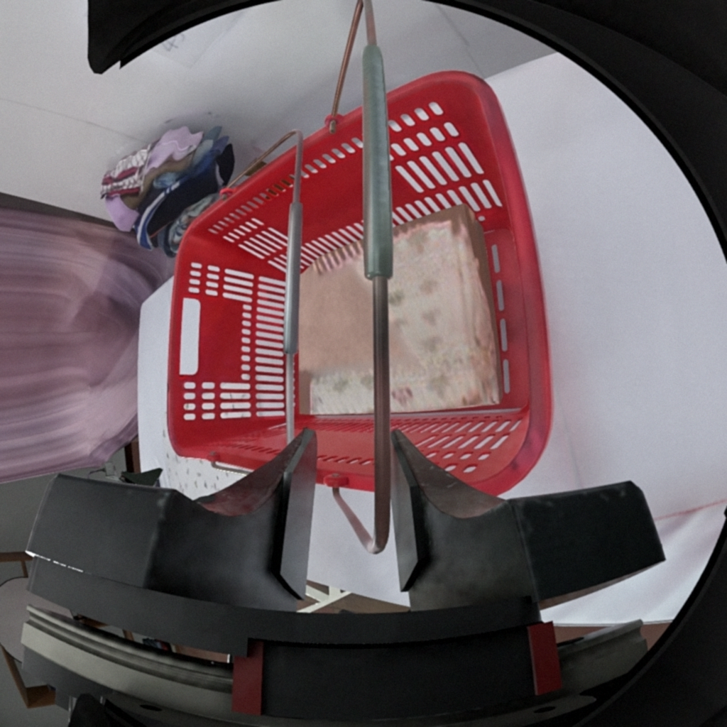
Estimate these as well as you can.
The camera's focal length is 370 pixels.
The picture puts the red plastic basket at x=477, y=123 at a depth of 27 centimetres.
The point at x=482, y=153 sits 31 centimetres from the camera.
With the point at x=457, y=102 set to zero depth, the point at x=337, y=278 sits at 24 centimetres.
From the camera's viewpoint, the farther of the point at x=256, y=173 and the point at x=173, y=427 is the point at x=173, y=427.
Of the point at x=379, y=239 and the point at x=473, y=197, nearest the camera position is the point at x=379, y=239.
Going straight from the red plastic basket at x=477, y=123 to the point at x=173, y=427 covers 51 centimetres.
